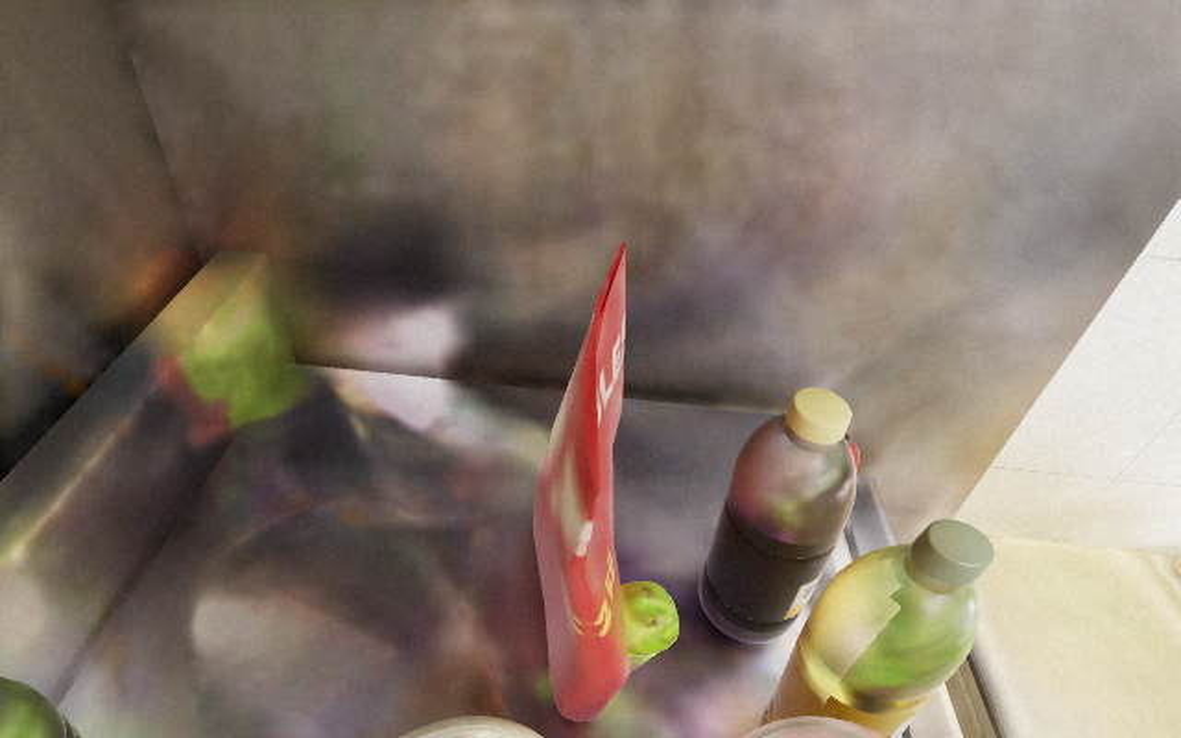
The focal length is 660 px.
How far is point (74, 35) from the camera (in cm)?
51.7
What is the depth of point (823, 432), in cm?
43.2
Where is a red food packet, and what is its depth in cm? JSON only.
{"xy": [578, 563], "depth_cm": 33.0}
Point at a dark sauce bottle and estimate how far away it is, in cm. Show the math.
Position in the image: (764, 587)
Edge pixels: (719, 513), (834, 551)
Apparent span = √((834 − 719)² + (551 − 513)²) = 121 px
Physical span ≈ 8.8 cm
Depth = focal length × physical span ÷ apparent span = 660 × 8.8 ÷ 121 = 48.0 cm
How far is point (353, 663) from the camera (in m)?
0.527
